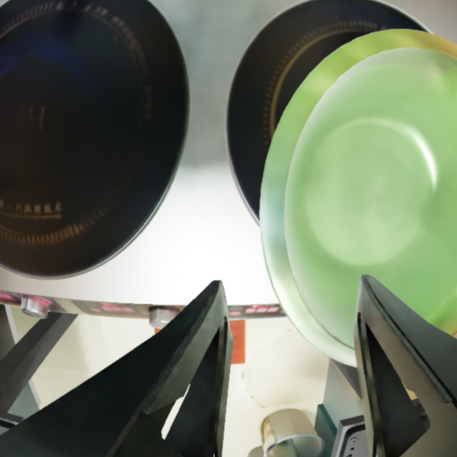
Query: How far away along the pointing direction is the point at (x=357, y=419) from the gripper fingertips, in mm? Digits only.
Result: 68
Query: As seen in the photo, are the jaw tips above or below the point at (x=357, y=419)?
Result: above
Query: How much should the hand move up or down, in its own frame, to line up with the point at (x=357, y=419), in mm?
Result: down 304
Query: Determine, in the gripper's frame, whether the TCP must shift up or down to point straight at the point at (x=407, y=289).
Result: down
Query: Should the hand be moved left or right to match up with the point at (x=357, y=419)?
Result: right
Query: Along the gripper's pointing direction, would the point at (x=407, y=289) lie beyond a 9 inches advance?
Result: no
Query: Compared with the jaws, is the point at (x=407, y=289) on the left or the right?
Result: right
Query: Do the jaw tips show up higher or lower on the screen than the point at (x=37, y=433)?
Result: higher
